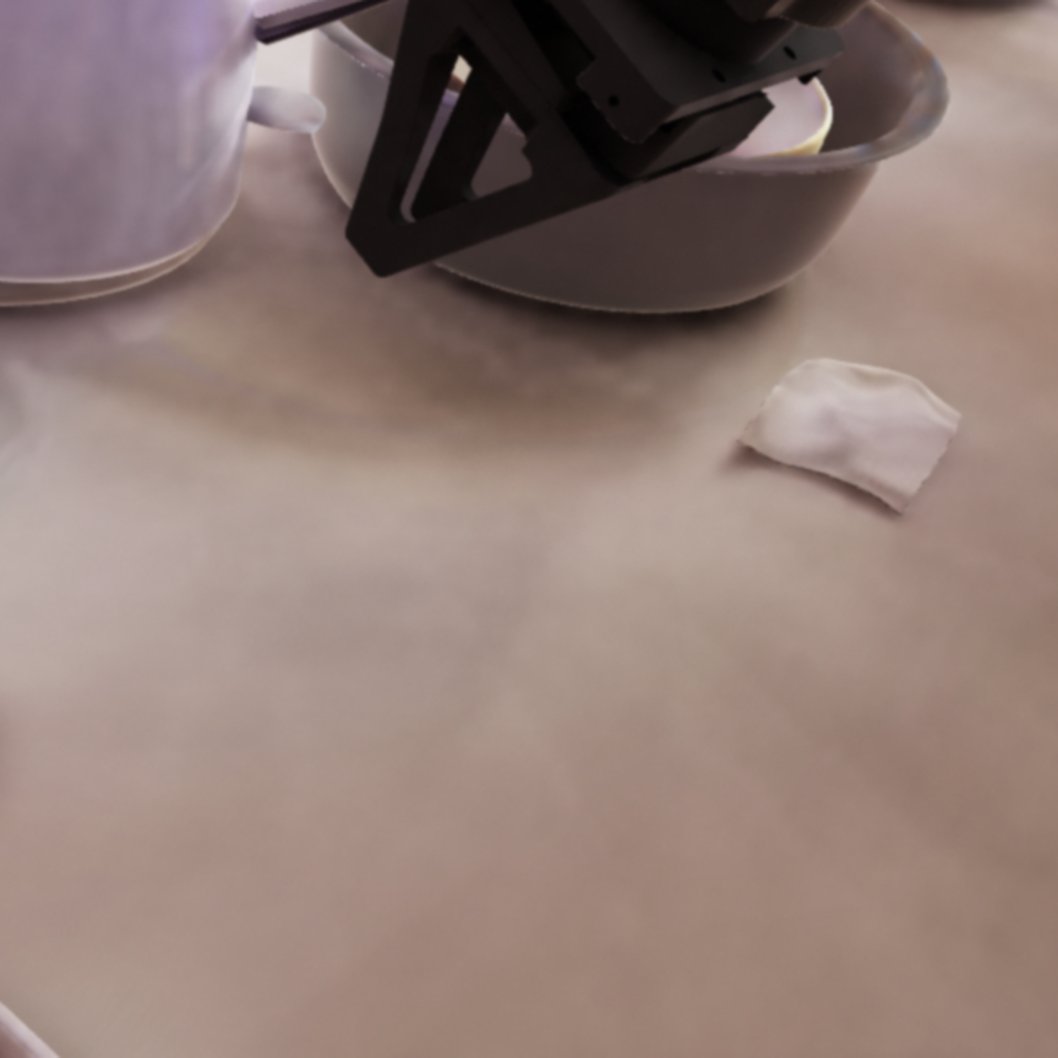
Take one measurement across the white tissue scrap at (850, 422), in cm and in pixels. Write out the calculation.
Physical size: about 5.2 cm
Edges: (773, 390), (938, 459)
Size in the image = sqrt((938 - 773)^2 + (459 - 390)^2) = 179 px
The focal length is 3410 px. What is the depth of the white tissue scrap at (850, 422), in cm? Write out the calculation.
Distance from the camera = focal length * physical size / size in the image = 3410 * 5.2 / 179 = 99.1 cm
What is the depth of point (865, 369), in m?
1.046
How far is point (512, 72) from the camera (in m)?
0.755
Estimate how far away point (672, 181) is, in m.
1.015
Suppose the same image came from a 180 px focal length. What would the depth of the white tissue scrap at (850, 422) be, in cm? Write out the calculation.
Distance from the camera = focal length * physical size / size in the image = 180 * 5.2 / 179 = 5.2 cm
